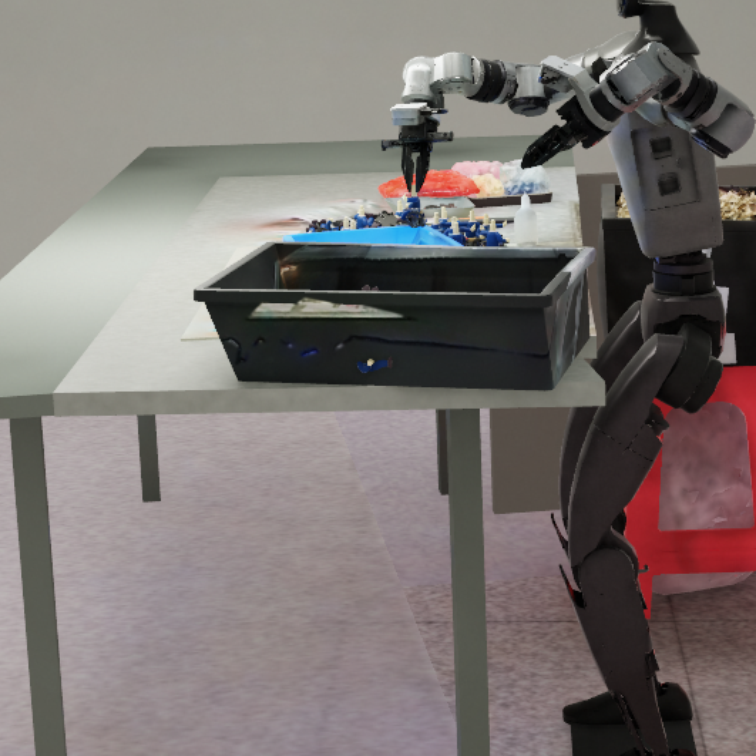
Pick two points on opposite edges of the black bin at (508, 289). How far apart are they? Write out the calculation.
True size ≈ 48.4 cm
Edges: (208, 312), (589, 319)
Size in the image = √((589 − 208)² + (319 − 312)²) = 381 px
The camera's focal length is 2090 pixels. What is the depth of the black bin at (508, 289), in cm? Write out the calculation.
Distance from the camera = focal length × true size ÷ size in the image = 2090 × 48.4 ÷ 381 = 265.5 cm
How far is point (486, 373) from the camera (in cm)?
246.7
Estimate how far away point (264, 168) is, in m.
4.326
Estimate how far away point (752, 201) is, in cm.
372.7
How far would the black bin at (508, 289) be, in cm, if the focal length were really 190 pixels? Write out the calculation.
Distance from the camera = focal length × true size ÷ size in the image = 190 × 48.4 ÷ 381 = 24.1 cm
